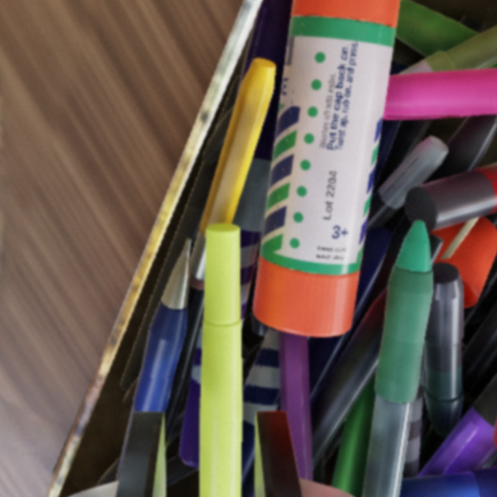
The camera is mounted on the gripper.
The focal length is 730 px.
**Question:** I'm aiming for the dark red marker at x=492, y=183: left or right from here? Answer in a sentence.
**Answer:** To line up with the dark red marker at x=492, y=183, the gripper must shift right.

**Question:** What's the forward offset of the olive-green pen at x=493, y=46 from the fingertips along the tool axis (centimetres)? Answer in a sentence.
**Answer:** To be level with the olive-green pen at x=493, y=46, the gripper must still advance 4.7 cm.

**Question:** How far left/right, up/down and in/out from the fingertips is the lime highlighter at x=226, y=327 (centimetres)? Answer in a sentence.
**Answer:** The hand-frame displacement from the fingertips to the lime highlighter at x=226, y=327 is 0.4 cm to the right, 2.5 cm up and 1.3 cm forward.

**Question:** distance left right from fingers to the glue stick at x=318, y=146 (centimetres)? Answer in a sentence.
**Answer:** The lateral shift required before the jaws line up with the glue stick at x=318, y=146 is 2.6 cm to the right.

**Question:** Is the olive-green pen at x=493, y=46 on the left or right of the gripper as seen in the photo? Answer in a sentence.
**Answer:** Relative to my fingers, the olive-green pen at x=493, y=46 is on my right.

**Question:** TCP to pixel x=337, y=313, side/vertical/depth components (centimetres)? Answer in a sentence.
**Answer:** Getting the fingertips onto pixel x=337, y=313 requires moving 3.2 cm to the right, 2.7 cm up and 1.7 cm forward.

**Question:** How much reach is still needed along the approach axis to get level with the glue stick at x=318, y=146 (centimetres)? Answer in a sentence.
**Answer:** Moving straight along its axis, the tool tip reaches the level of the glue stick at x=318, y=146 after 1.8 cm.

